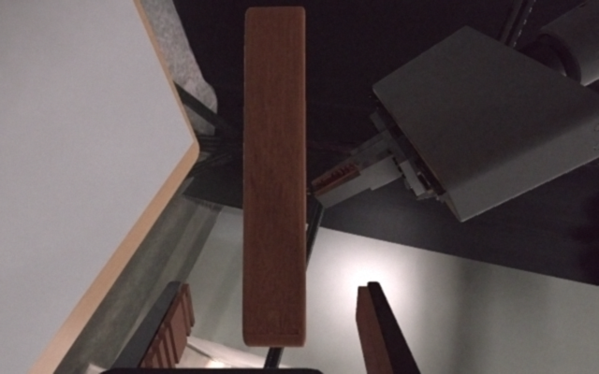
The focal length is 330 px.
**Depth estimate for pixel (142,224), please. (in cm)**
57.5

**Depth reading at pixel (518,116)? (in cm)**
17.5

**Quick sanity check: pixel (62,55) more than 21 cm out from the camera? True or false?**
true

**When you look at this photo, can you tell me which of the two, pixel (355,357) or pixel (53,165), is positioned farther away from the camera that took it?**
pixel (355,357)

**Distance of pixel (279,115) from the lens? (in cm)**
10.9

